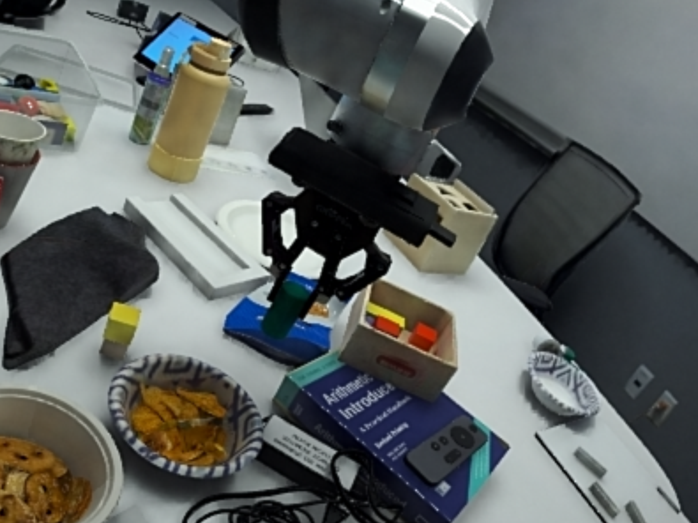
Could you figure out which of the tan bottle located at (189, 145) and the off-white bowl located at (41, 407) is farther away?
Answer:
The tan bottle.
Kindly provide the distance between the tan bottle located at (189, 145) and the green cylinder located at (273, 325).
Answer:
48.6 cm.
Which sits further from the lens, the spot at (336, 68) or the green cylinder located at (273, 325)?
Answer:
The green cylinder located at (273, 325).
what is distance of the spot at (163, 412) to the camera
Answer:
52.1 cm.
